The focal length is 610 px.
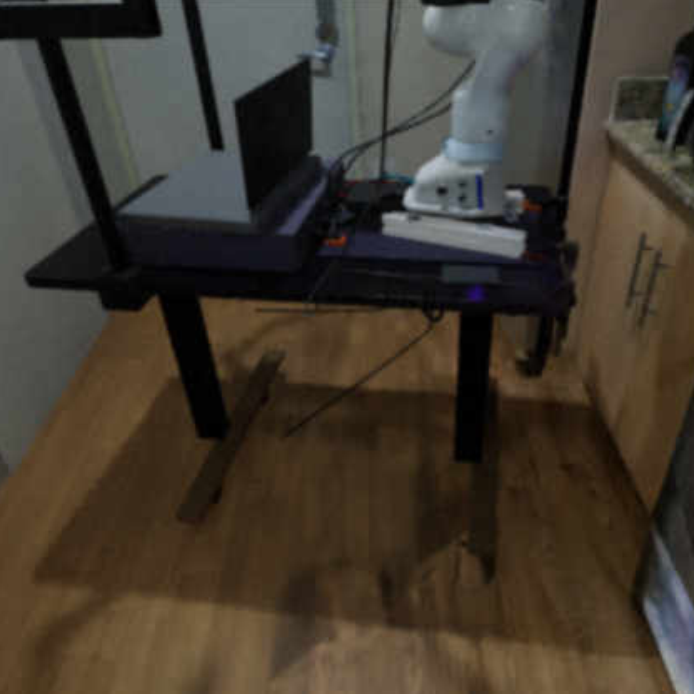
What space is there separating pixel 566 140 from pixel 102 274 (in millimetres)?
1249

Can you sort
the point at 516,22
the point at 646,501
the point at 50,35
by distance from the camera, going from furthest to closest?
the point at 646,501 → the point at 516,22 → the point at 50,35

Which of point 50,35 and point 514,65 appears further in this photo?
point 514,65

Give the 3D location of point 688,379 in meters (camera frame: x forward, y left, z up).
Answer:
(1.267, -0.745, -0.071)

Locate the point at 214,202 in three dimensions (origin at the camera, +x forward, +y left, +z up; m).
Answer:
(1.253, 0.265, 0.292)

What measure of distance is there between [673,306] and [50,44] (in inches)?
51.70

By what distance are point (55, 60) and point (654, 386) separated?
4.632 feet

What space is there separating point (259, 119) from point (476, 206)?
0.451 meters

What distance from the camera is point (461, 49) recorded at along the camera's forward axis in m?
1.095

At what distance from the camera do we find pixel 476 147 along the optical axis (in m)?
1.161

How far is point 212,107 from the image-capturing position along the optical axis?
5.220 ft

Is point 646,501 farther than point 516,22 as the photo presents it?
Yes

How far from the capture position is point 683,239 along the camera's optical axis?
126.0 centimetres

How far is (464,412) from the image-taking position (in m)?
1.602

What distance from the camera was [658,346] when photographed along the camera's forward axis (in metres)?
1.404

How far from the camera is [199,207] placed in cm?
123.5

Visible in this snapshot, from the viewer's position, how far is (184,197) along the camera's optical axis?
128.5 cm
